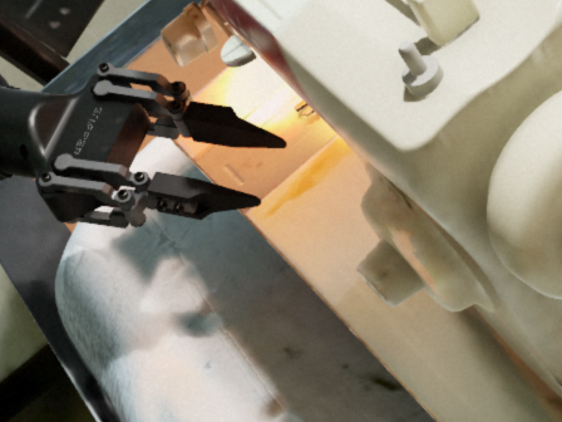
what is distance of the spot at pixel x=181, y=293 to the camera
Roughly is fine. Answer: Maybe 90 cm.
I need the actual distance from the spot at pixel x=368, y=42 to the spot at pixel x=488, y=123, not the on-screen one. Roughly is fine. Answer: Around 6 cm.
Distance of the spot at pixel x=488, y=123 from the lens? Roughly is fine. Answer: Its depth is about 53 cm.
